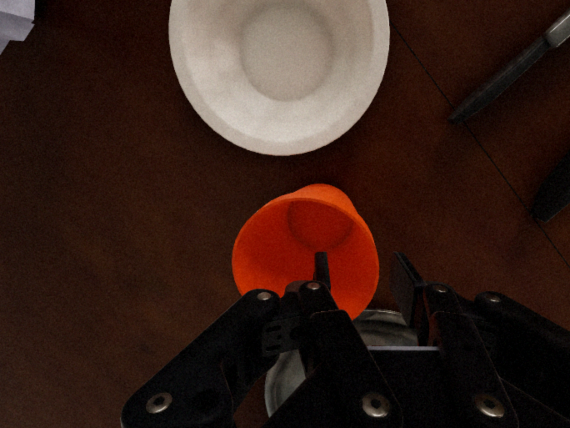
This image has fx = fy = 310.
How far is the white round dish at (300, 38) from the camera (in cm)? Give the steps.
Real size ≈ 13.8 cm
Edge pixels: (170, 45), (389, 45)
Size in pixels = 389 − 170 = 219 px
Depth = focal length × real size ÷ size in pixels = 310 × 13.8 ÷ 219 = 19.5 cm
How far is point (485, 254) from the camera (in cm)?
24.6
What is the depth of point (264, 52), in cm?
21.8
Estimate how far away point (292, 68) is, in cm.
21.9
